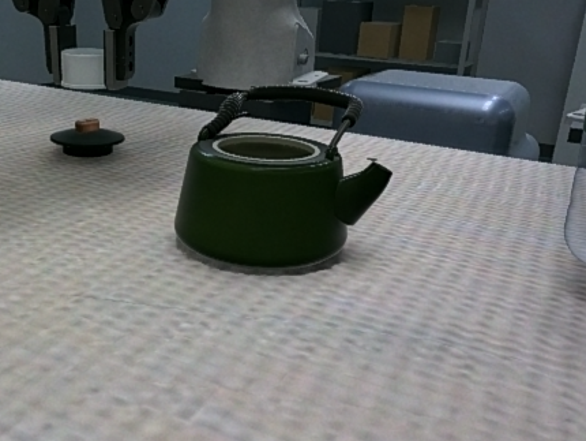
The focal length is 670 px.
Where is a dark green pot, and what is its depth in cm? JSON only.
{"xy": [245, 208], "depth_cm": 33.2}
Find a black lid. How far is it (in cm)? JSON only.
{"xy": [91, 141], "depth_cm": 53.4}
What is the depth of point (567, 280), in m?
0.35
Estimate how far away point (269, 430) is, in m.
0.22
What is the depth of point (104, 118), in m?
0.70
